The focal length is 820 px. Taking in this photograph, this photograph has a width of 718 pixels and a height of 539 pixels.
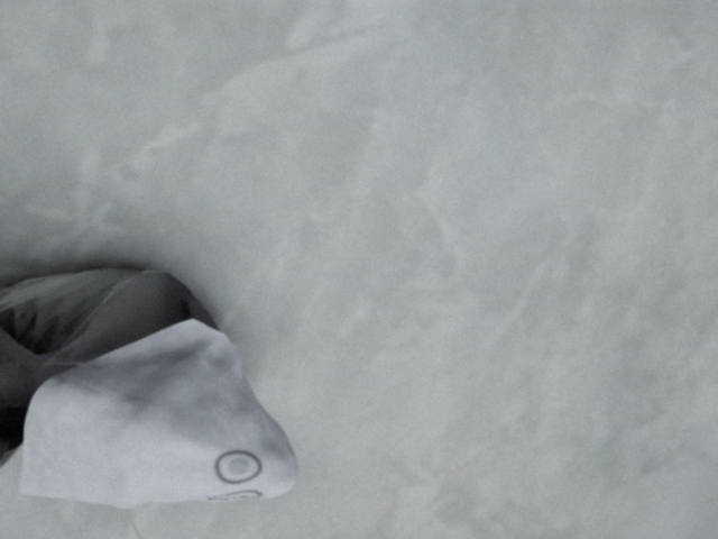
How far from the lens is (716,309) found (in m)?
0.383

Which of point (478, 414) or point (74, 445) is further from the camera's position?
point (478, 414)

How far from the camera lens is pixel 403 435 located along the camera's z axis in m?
0.391

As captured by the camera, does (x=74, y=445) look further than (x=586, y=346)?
No

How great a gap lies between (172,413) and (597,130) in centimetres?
22.7

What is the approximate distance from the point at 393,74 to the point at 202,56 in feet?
0.291

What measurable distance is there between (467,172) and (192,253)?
0.441ft

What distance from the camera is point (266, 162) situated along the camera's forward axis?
1.253 ft

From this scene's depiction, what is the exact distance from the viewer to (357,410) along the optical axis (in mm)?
391

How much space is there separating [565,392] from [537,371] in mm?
17

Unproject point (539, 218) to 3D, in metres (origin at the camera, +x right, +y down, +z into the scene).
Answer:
(0.084, -0.024, 0.381)

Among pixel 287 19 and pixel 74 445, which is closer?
pixel 74 445

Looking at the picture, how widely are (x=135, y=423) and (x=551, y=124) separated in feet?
0.738

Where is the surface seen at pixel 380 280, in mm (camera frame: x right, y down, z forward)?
(10, 5, 385)

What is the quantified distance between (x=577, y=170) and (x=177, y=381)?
20.3 centimetres

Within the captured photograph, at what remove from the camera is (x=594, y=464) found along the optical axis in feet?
1.281

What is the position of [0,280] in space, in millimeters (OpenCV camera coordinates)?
(-171, 5, 389)

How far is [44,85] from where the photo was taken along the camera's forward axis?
38.1 centimetres

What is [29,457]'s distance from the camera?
0.321m

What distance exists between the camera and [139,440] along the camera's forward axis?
11.74 inches

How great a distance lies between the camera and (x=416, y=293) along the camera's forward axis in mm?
385
